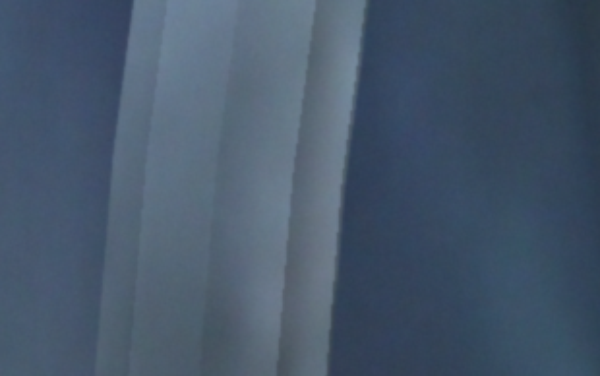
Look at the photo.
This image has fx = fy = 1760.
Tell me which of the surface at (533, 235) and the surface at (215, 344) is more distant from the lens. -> The surface at (533, 235).
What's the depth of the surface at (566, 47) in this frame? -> 13.9 cm.
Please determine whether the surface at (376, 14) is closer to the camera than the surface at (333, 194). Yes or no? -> No.
